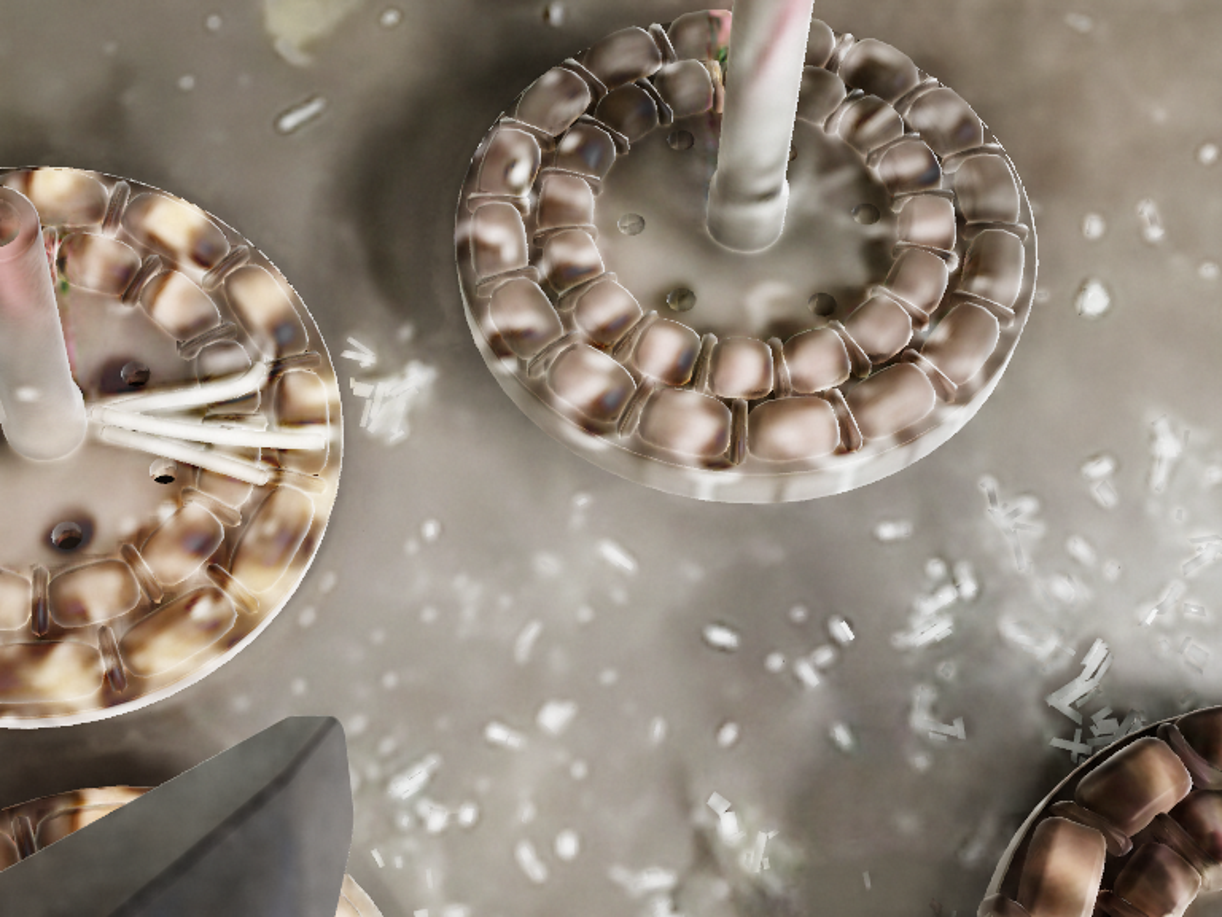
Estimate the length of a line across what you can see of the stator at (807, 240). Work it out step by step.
True span ≈ 13.4 cm
Edges: (469, 327), (1022, 186)
Span in pixels = √((1022 − 469)² + (327 − 186)²) = 571 px
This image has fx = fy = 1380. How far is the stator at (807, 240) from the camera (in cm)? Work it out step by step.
Depth = focal length × true span / span in pixels = 1380 × 13.4 / 571 = 32.4 cm
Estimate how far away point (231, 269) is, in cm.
34.8
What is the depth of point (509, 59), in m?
0.39
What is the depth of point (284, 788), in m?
0.09
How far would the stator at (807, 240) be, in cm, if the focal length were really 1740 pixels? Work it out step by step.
Depth = focal length × true span / span in pixels = 1740 × 13.4 / 571 = 40.8 cm
